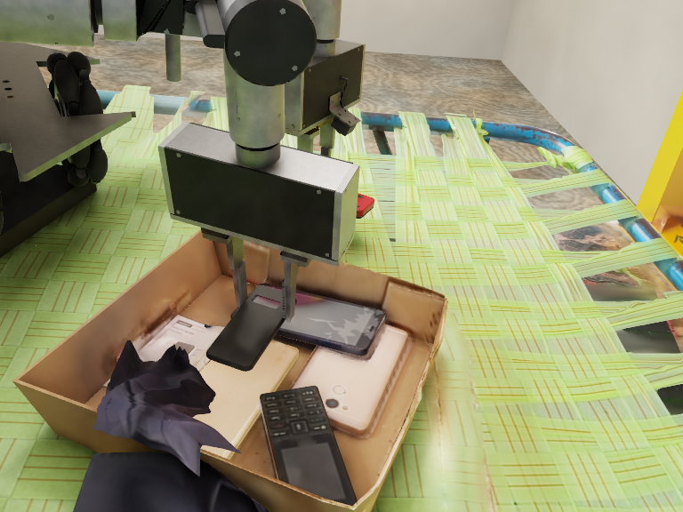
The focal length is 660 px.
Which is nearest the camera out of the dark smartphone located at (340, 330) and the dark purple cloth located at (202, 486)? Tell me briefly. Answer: It looks like the dark purple cloth is nearer.
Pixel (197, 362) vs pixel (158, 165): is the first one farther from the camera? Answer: no
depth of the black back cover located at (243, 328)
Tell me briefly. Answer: It's about 629 millimetres away.
